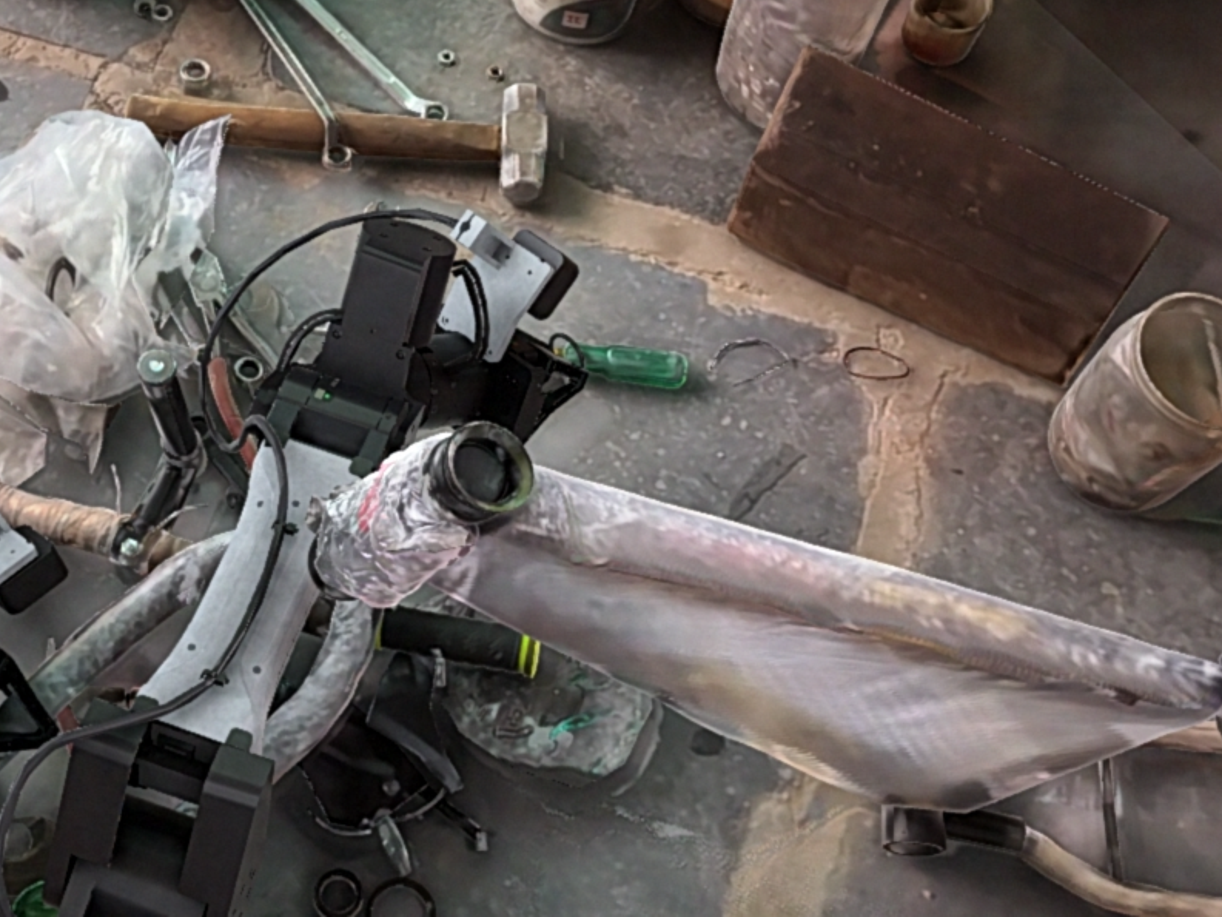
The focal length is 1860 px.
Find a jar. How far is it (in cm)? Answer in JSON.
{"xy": [1159, 362], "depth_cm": 130.1}
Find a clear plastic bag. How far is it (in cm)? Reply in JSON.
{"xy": [70, 253], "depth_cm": 120.8}
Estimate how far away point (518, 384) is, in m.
1.124
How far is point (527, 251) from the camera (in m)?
1.123
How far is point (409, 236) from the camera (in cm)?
106.5
